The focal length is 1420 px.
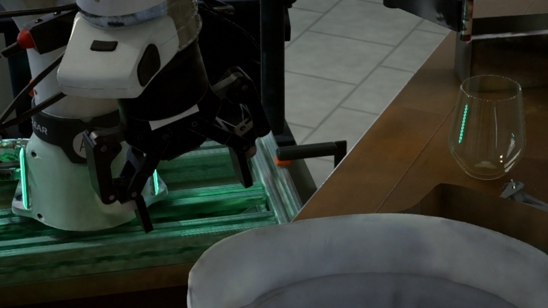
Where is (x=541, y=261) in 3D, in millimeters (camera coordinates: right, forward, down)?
(171, 905, 69)

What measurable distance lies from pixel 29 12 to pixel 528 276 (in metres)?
0.465

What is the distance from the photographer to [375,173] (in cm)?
168.1

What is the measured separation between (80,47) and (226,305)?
0.241 metres

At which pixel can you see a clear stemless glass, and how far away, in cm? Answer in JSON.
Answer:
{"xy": [490, 123], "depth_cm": 161.1}

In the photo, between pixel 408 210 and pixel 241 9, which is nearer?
pixel 408 210

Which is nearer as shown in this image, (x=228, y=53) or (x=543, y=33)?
(x=543, y=33)

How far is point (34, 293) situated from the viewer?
167.0 centimetres

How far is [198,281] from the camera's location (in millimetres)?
895

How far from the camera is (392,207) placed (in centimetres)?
161.0

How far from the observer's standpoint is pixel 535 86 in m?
1.889

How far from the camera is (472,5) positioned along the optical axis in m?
1.774

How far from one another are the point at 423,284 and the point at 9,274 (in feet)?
2.645

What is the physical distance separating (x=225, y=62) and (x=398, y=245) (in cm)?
105.3

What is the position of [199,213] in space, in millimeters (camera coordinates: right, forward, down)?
(-93, 1762, 73)

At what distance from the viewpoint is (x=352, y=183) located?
1659mm

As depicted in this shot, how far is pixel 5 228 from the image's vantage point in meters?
1.707

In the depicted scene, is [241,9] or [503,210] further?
[241,9]
